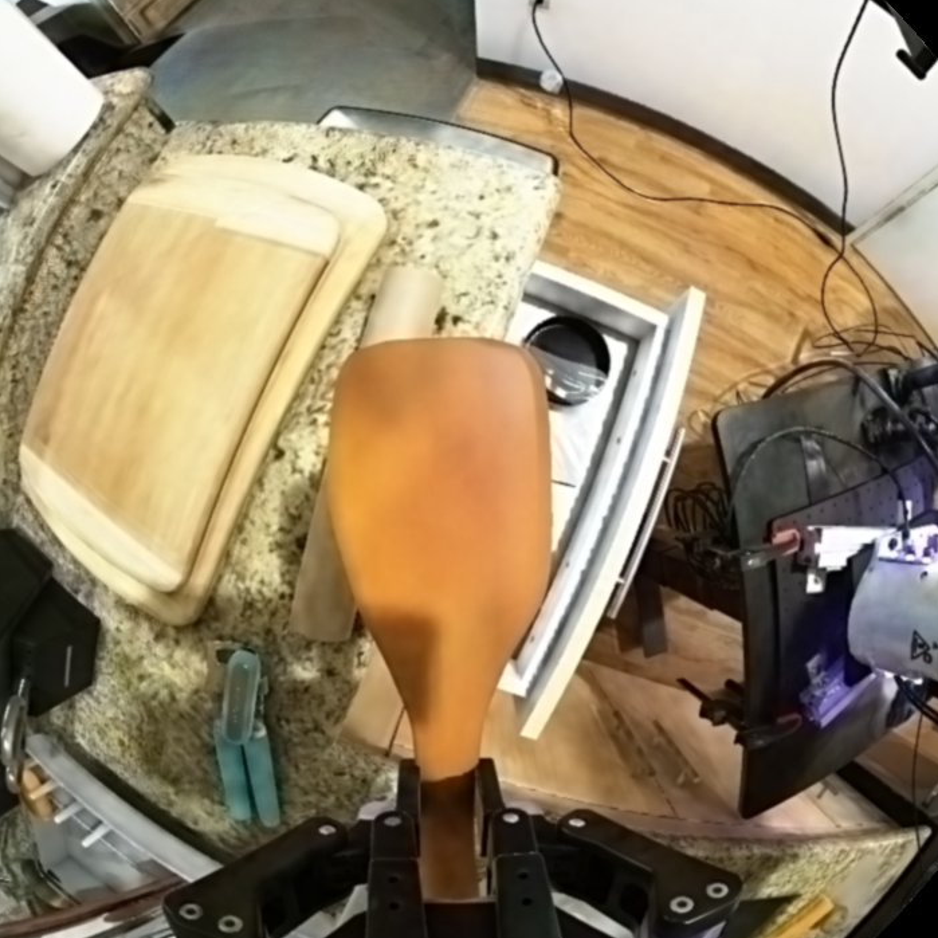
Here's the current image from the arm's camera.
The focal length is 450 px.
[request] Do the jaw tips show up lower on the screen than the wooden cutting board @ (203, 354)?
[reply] Yes
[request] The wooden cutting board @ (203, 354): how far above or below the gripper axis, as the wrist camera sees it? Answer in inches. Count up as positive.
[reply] 9.1
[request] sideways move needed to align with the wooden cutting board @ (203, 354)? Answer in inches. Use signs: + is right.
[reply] -7.6
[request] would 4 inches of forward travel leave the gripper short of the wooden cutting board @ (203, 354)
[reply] Yes
